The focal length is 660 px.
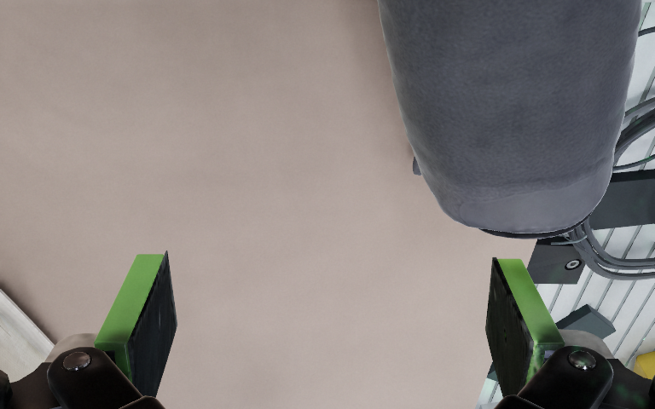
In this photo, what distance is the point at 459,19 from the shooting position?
0.21 metres

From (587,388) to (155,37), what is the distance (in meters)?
0.21

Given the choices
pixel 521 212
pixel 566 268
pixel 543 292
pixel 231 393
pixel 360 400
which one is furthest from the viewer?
pixel 543 292

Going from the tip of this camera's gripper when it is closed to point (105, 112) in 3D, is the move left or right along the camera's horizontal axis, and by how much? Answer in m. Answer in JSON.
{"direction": "left", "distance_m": 0.099}

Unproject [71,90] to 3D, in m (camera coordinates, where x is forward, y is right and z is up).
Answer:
(0.279, -0.109, 0.048)

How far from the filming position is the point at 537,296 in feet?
0.50

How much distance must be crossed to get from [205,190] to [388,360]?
0.22 metres

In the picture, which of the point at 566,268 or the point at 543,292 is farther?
the point at 543,292

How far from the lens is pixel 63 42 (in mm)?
263

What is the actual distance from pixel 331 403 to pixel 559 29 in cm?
37.9

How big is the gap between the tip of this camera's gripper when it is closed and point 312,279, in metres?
0.21

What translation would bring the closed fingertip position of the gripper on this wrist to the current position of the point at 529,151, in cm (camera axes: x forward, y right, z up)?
(5.7, 7.4, 3.8)

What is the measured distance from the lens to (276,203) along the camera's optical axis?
34.8 cm

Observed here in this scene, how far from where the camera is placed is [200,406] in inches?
19.01

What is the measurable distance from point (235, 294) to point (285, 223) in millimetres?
65

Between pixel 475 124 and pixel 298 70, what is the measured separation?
9.1 centimetres

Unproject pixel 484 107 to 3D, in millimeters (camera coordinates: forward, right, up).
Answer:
(233, 56, 34)

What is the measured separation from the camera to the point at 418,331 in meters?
0.46

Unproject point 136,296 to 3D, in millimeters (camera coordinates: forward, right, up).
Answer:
(152, -44, -21)

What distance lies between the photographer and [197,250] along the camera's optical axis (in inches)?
14.30

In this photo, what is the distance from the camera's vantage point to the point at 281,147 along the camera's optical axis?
0.32 metres

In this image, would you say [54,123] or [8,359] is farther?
[8,359]

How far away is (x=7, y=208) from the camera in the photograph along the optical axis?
0.32 meters

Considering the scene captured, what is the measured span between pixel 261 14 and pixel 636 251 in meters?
0.56

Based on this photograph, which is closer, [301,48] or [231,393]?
[301,48]

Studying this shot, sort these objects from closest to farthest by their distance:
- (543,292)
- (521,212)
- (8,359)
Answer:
(521,212), (8,359), (543,292)

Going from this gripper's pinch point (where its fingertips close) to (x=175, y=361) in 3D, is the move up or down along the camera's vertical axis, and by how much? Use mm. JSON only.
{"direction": "down", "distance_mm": 87}
